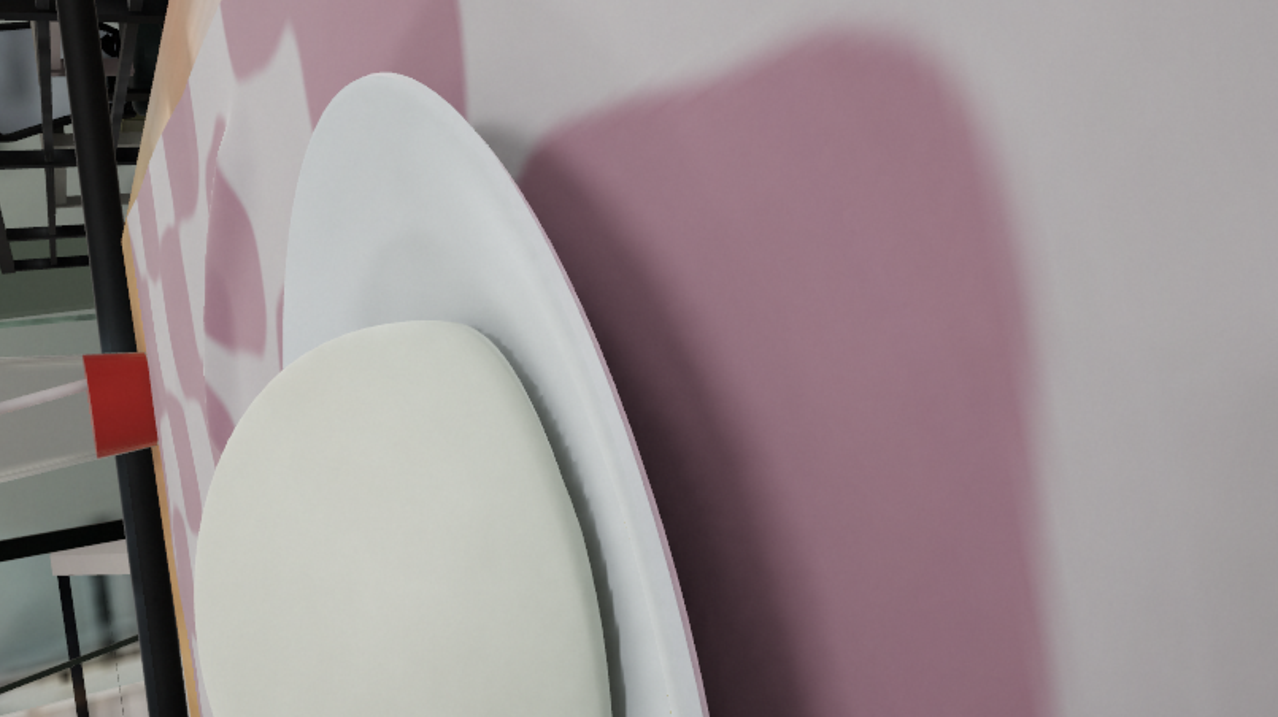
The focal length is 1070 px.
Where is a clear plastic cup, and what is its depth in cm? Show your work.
Position in the image: (43, 405)
Edge pixels: (25, 355), (40, 472)
Size in pixels = sqrt((40 - 25)^2 + (472 - 355)^2) = 118 px
Real size: about 7.9 cm
Distance = focal length * real size / size in pixels = 1070 * 7.9 / 118 = 71.6 cm
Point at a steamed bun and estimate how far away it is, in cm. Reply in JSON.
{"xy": [381, 622], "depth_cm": 11.3}
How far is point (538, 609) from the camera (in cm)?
11.4
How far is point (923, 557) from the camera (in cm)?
8.2
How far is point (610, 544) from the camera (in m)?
0.116
